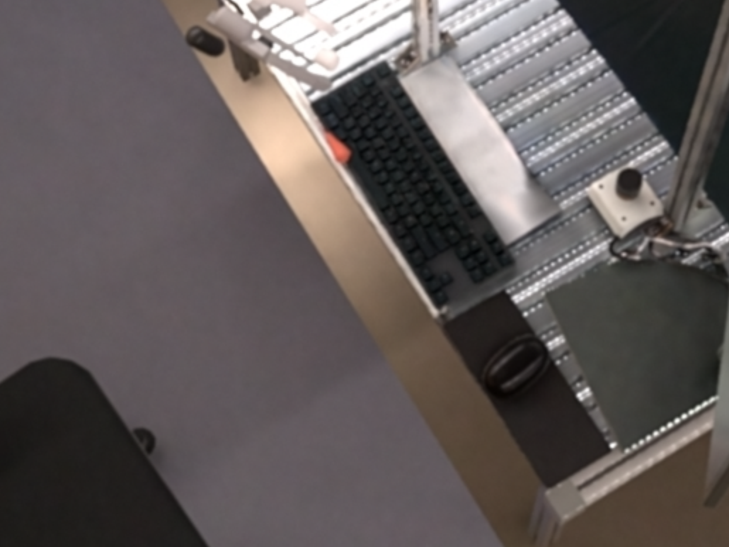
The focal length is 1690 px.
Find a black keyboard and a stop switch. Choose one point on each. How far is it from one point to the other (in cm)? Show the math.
Black keyboard: pixel (391, 170), depth ≈ 236.7 cm
Stop switch: pixel (619, 203), depth ≈ 229.8 cm
Gap across the image ≈ 30.9 cm
Depth gap = 236.7 - 229.8 = 6.9 cm
Distance = √(gap across the image² + depth gap²) = √(30.9² + 6.9²) = 31.7 cm
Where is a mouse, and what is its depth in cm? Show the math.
Position in the image: (520, 369)
Edges: (487, 393), (544, 342)
Size in pixels = √((544 - 487)² + (393 - 342)²) = 76 px
True size ≈ 10.3 cm
Distance = focal length · true size / size in pixels = 1690 · 10.3 / 76 = 229.0 cm
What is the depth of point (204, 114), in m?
3.259
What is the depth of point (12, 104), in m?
3.292
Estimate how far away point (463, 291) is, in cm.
230.0
